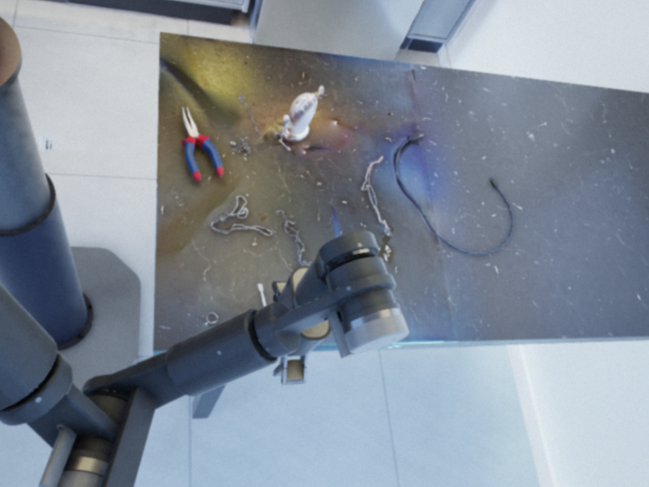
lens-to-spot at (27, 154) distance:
982 mm
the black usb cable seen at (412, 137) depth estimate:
1242 mm
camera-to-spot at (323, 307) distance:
519 mm
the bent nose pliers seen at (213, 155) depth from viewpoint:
1072 mm
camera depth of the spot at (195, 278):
984 mm
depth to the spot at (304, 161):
1152 mm
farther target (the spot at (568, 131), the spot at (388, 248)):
The spot at (568, 131)
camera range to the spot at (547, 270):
1198 mm
